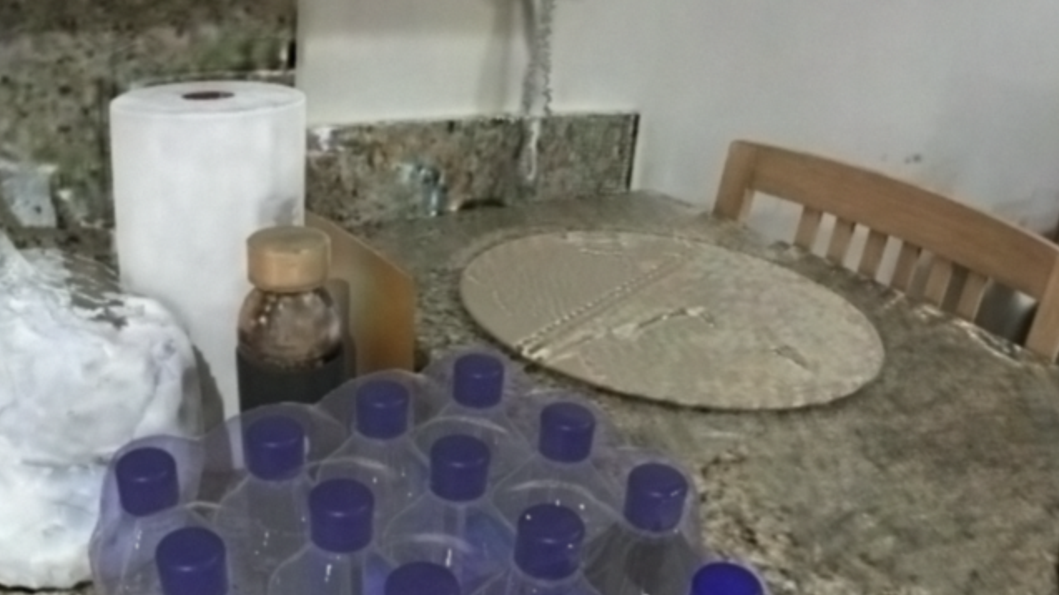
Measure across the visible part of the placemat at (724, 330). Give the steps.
Physical size ≈ 36.0 cm
Opposite edges: (460, 278), (882, 362)
Size in the image = √((882 − 460)² + (362 − 278)²) = 430 px
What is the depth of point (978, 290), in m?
0.850
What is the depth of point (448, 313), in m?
0.687
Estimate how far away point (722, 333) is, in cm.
68.3
